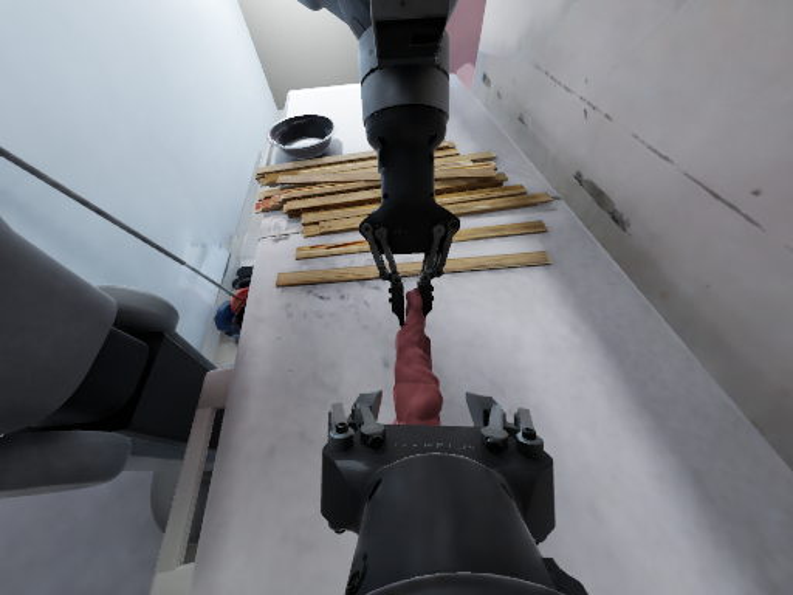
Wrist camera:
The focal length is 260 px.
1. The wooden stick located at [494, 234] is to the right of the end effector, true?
yes
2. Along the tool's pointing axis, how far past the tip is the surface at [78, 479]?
Roughly 6.9 cm.
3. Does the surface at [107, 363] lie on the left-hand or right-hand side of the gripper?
Going by the photo, left.
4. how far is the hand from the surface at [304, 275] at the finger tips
34.3 cm.
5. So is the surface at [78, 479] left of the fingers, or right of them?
The answer is left.
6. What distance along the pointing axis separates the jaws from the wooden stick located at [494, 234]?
29.0 cm more.
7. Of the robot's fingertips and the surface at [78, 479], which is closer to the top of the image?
The robot's fingertips are nearer the top of the image than the surface at [78, 479].
